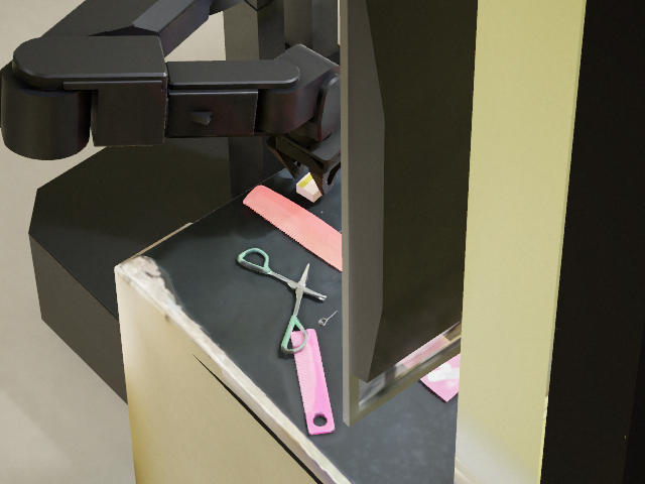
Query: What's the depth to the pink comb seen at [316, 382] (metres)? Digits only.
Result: 2.83
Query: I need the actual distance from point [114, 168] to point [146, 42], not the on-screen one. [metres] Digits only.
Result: 1.05
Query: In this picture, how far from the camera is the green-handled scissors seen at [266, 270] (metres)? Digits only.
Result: 2.93
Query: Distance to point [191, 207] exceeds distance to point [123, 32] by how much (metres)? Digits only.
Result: 0.92
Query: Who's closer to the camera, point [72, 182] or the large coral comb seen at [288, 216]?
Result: large coral comb seen at [288, 216]
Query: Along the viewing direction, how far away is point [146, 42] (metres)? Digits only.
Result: 2.79
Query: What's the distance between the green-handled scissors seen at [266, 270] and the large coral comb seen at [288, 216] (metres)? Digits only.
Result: 0.09
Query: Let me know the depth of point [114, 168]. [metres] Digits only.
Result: 3.83
